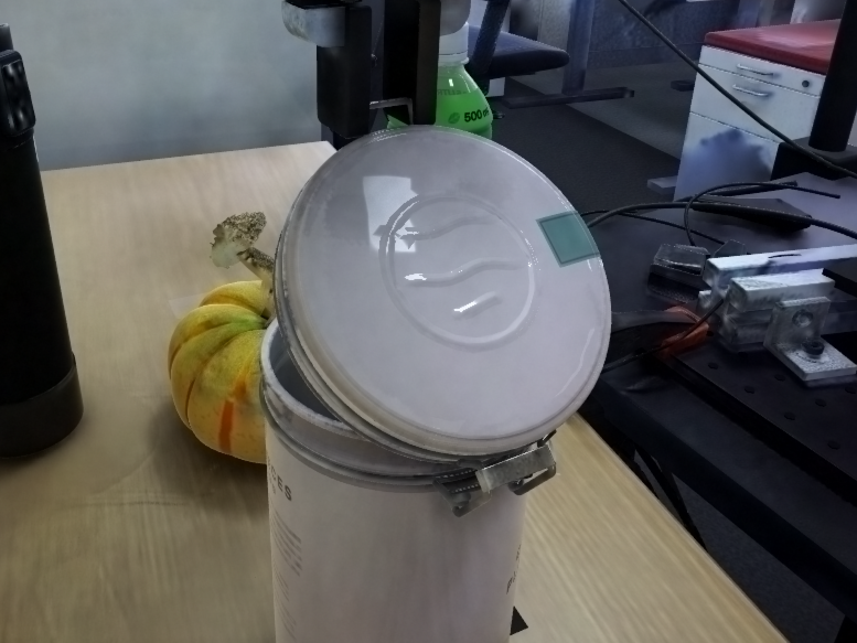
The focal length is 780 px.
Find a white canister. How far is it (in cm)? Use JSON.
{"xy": [429, 287], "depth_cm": 19.8}
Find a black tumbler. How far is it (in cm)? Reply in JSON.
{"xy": [21, 373], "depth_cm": 41.2}
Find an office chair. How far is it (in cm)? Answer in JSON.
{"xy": [485, 49], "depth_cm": 201.6}
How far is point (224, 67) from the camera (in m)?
0.879
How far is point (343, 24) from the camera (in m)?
0.212
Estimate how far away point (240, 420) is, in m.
0.393
